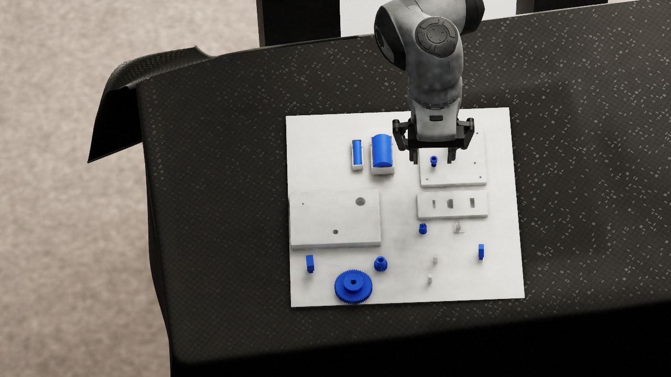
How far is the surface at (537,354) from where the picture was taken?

Approximately 4.47 m.

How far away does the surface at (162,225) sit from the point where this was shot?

4.49 m, roughly.

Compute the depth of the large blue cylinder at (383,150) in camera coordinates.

Looks like 4.52 m.

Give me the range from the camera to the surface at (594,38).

I'd estimate 4.69 m.

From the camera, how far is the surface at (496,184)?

Looks like 4.52 m.

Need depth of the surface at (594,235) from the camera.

It's 4.47 m away.

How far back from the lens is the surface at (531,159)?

Its depth is about 4.55 m.

